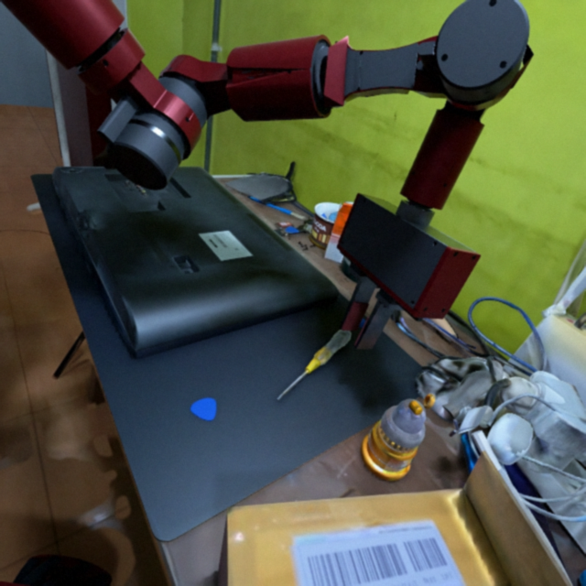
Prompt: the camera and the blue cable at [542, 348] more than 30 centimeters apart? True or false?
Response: true

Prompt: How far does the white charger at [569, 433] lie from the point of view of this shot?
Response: It's about 38.3 centimeters away.

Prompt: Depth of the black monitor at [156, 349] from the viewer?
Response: The depth is 46.4 centimeters.

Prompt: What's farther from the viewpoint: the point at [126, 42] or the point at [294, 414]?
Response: Farther: the point at [294, 414]

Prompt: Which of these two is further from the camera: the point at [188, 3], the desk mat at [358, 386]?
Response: The point at [188, 3], I'd say.

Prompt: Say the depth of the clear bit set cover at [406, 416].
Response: Looks like 36.3 centimeters.

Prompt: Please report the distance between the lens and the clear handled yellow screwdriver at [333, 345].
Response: 52.6 centimeters.

